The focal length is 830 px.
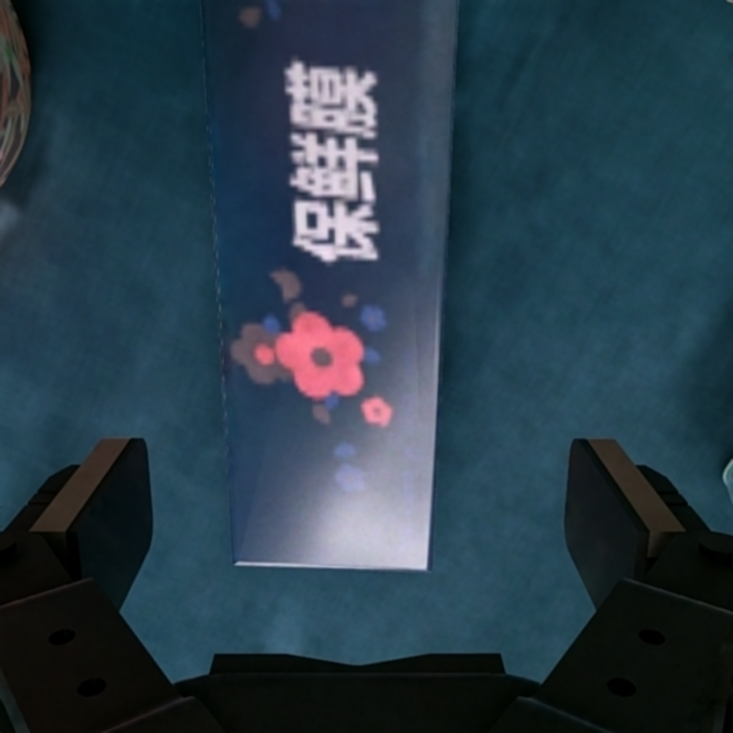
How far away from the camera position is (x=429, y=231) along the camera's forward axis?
18.8 centimetres

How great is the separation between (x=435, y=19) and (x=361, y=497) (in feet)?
0.368

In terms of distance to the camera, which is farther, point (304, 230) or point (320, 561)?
point (320, 561)

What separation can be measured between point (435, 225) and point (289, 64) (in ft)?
0.153

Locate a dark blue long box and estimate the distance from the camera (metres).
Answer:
(301, 294), 0.192 metres

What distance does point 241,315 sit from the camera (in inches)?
7.62

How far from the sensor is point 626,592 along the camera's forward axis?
0.089 m

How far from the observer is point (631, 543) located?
0.117m

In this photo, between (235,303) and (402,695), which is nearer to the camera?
(402,695)

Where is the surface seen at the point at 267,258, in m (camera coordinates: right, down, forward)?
(-0.023, -0.025, 0.189)

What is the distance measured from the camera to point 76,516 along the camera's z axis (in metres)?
0.117

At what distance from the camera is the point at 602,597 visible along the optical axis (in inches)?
5.14

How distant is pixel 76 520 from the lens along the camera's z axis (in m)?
0.116

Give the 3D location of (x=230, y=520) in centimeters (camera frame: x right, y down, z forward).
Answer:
(-3.4, 3.9, 21.1)

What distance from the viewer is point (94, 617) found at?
0.084 meters

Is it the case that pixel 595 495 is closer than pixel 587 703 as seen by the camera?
No

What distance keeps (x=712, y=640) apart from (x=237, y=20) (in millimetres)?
149
